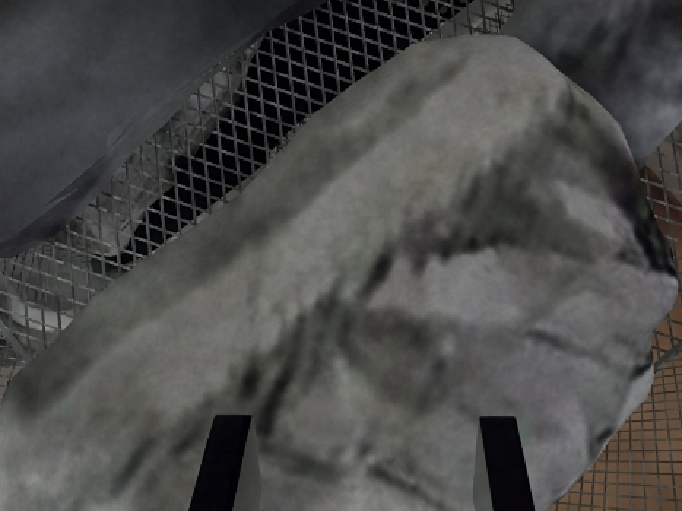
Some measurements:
the surface at <630, 378> observed depth (inches) = 8.4
3D distance between the surface at <263, 273> and the surface at <630, 378> (inches) = 4.1
depth reading for the surface at <614, 253> (inches) = 8.5
range to the surface at <256, 224> (inches) = 8.7
spatial distance the surface at <256, 224> to the surface at <308, 397> (inches) = 2.0
range the surface at <320, 162> to the surface at <529, 9> (inches) = 3.4
sensor-to-surface at <308, 397> distance (inches) = 8.2
range to the surface at <320, 162> (inches) = 8.7
